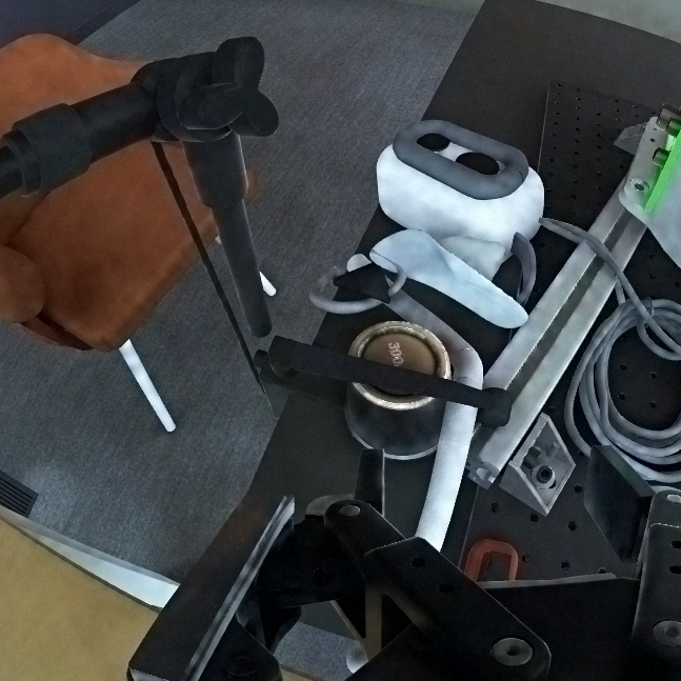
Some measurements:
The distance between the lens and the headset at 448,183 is 36.2 centimetres.
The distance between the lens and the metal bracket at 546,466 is 29.4 centimetres.
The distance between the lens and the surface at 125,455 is 123.6 centimetres.
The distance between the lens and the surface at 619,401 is 32.9 centimetres.
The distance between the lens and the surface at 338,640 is 98.0 centimetres.
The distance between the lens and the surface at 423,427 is 29.2 centimetres.
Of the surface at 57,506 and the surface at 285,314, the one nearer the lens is the surface at 57,506.
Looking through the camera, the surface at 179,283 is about 151.9 centimetres away.
